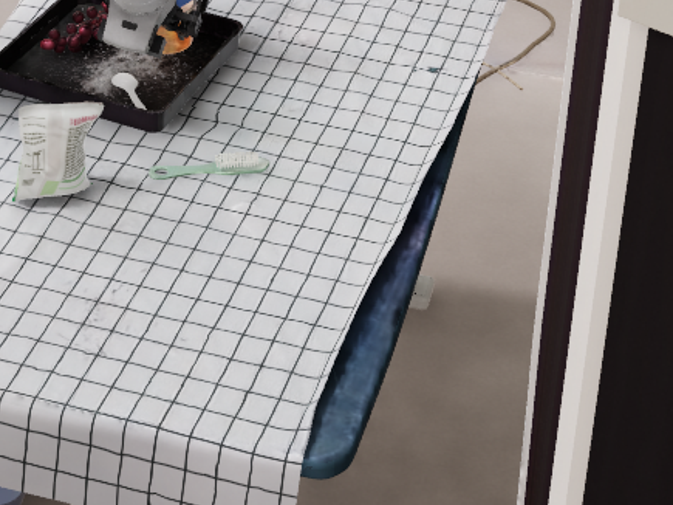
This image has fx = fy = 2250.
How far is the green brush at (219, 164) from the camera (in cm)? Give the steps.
Actual size ≈ 16.2 cm
Endpoints: (150, 169), (269, 161)
Apparent size = √((269 - 150)² + (169 - 161)²) = 119 px
Distance = focal length · actual size / apparent size = 2250 · 16.2 / 119 = 306.3 cm
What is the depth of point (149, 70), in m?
3.264
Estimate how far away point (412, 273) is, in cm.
289.7
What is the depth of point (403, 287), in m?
2.868
